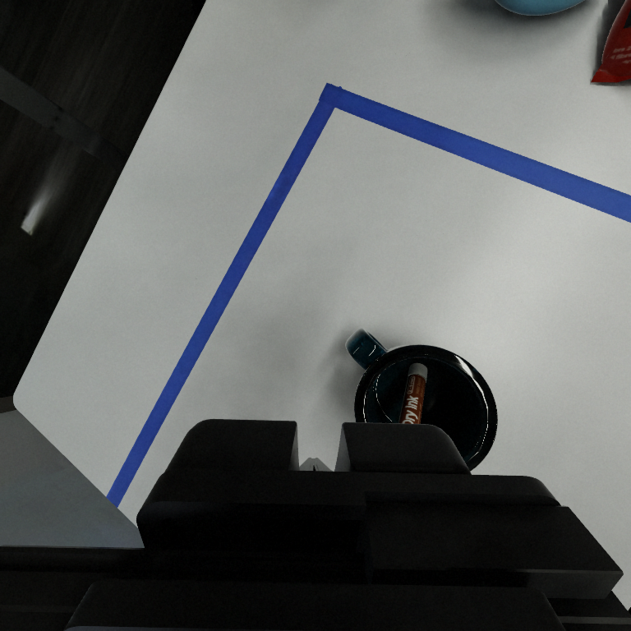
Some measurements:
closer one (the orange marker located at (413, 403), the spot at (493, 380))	the orange marker located at (413, 403)
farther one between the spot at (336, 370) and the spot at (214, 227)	the spot at (214, 227)
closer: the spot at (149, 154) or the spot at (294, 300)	the spot at (294, 300)
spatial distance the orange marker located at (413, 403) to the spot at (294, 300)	18 centimeters
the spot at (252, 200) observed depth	36 centimeters
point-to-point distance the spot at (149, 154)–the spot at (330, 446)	48 centimeters
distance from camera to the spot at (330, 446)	32 centimeters
